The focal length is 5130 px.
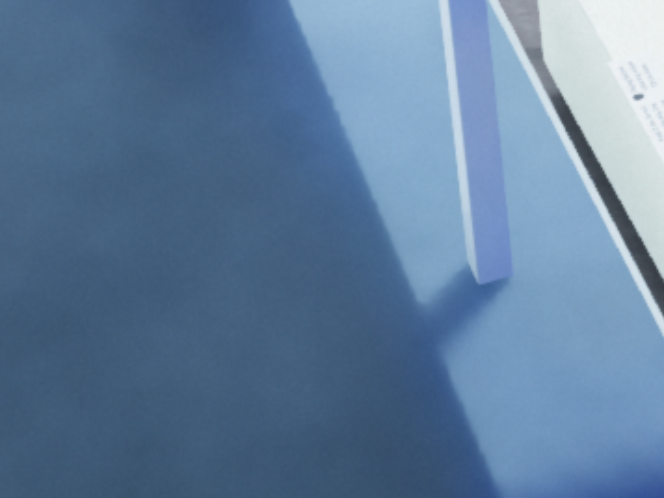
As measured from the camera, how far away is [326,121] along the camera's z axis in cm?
563.2

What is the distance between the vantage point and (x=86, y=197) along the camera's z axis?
558.6 cm

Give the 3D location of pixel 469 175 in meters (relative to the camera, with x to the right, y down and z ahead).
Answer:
(0.143, -0.076, 5.320)

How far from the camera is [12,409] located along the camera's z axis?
5383 millimetres

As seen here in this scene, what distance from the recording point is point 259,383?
17.634 ft

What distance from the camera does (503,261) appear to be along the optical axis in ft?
17.800

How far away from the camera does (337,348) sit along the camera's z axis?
212.56 inches

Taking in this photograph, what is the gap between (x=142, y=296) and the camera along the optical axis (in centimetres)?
547.7

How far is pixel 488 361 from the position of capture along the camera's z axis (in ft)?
17.606

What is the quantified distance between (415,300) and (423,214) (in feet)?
0.411

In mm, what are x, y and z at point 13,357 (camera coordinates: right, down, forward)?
(-337, 115, 5433)

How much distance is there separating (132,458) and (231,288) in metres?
0.252

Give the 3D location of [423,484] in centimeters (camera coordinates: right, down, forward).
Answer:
(9.4, 24.1, 525.9)

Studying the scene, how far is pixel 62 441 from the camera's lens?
17.538 ft

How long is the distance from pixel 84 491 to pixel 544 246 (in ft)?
1.878

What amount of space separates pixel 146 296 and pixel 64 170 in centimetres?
21.9
